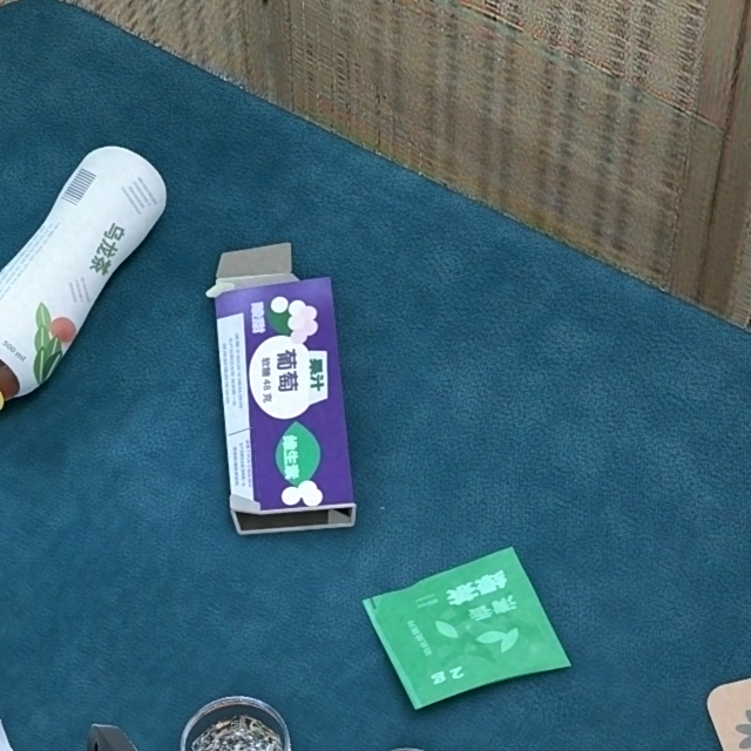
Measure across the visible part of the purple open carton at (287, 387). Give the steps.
Real size: about 7.5 cm
Opposite edges: (223, 395), (341, 382)
Apparent size = sqrt((341 - 223)^2 + (395 - 382)^2) = 119 px
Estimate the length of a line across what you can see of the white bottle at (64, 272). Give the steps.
Real size: about 5.6 cm
Opposite edges: (24, 245), (97, 295)
Apparent size = sqrt((97 - 24)^2 + (295 - 245)^2) = 88 px
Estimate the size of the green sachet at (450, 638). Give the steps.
Real size: about 9.5 cm
Opposite edges: (390, 660), (540, 606)
Apparent size = sqrt((540 - 390)^2 + (660 - 606)^2) = 159 px
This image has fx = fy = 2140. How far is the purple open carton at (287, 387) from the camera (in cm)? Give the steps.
Depth = focal length * real size / apparent size = 2140 * 7.5 / 119 = 134.9 cm
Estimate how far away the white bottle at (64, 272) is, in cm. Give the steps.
Depth = focal length * real size / apparent size = 2140 * 5.6 / 88 = 136.2 cm
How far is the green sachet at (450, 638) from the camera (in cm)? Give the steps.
Depth = focal length * real size / apparent size = 2140 * 9.5 / 159 = 127.9 cm
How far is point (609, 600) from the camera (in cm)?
125.1
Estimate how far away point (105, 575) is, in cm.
127.3
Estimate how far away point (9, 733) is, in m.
1.208
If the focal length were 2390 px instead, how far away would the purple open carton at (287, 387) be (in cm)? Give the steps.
Depth = focal length * real size / apparent size = 2390 * 7.5 / 119 = 150.6 cm
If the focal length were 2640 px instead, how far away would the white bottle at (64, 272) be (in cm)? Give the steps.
Depth = focal length * real size / apparent size = 2640 * 5.6 / 88 = 168.0 cm
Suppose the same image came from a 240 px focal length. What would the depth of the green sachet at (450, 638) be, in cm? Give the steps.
Depth = focal length * real size / apparent size = 240 * 9.5 / 159 = 14.3 cm
